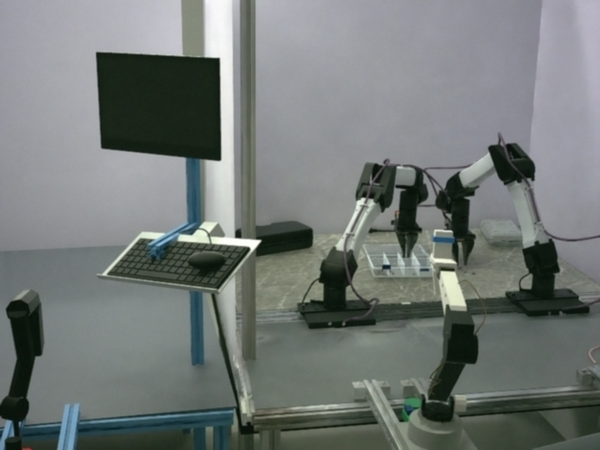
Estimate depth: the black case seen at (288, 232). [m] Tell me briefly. About 2.83m.
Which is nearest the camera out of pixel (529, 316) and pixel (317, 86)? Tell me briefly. Should be pixel (529, 316).
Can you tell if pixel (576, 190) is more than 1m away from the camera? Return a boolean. true
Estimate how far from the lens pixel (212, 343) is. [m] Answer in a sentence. The depth is 2.13m.
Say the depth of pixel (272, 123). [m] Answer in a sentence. That's 2.92m.
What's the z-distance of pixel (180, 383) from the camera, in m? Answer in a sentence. Its depth is about 1.91m.
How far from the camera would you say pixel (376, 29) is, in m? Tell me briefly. Depth: 2.89m.
